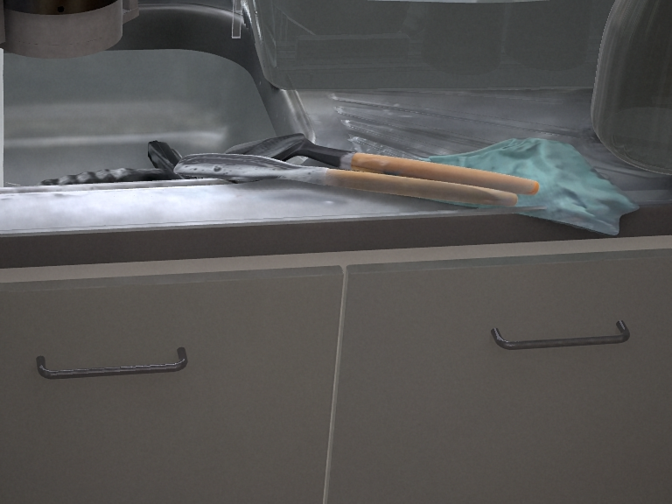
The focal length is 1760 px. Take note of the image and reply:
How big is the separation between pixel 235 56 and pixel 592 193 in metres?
0.459

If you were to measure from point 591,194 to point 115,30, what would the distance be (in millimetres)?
557

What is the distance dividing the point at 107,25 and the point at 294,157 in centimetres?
47.1

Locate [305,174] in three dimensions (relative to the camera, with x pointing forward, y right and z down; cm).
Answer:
(151.4, -2.6, -6.7)

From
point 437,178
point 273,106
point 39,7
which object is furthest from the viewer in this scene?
point 273,106

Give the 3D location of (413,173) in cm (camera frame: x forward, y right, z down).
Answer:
(152.3, 6.7, -6.8)

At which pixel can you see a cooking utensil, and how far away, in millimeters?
(191, 166), 1525 millimeters

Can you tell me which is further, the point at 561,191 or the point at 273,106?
the point at 273,106

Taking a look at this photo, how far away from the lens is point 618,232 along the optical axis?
1483mm

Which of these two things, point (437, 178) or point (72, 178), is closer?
point (437, 178)

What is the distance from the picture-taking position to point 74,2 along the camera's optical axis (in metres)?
1.076

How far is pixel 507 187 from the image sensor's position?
1.499 m

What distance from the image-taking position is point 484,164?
1558 millimetres

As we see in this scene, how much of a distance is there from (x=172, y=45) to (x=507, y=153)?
43.8 cm

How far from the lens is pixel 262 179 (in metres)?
1.510

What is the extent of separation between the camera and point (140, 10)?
1.809 m

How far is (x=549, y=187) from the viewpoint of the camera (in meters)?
1.529

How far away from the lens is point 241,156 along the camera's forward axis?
5.053ft
